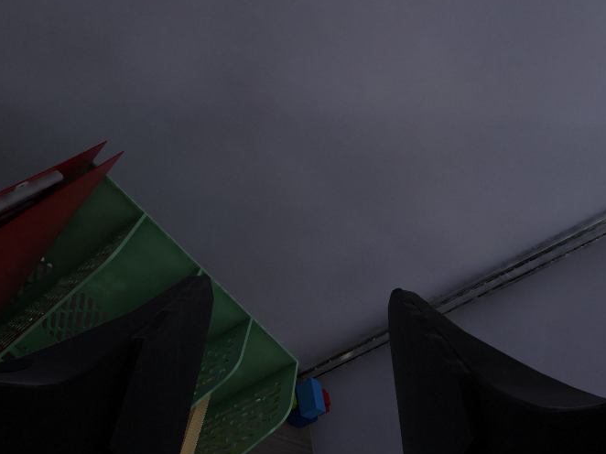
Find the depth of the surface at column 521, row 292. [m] about 0.954 m
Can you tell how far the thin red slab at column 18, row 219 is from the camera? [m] about 0.348 m
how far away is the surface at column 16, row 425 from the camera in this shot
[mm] about 60 mm
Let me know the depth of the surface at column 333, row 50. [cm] about 60.5 cm
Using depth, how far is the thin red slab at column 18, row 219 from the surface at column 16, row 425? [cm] about 32.9 cm
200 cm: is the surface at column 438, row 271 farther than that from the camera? no
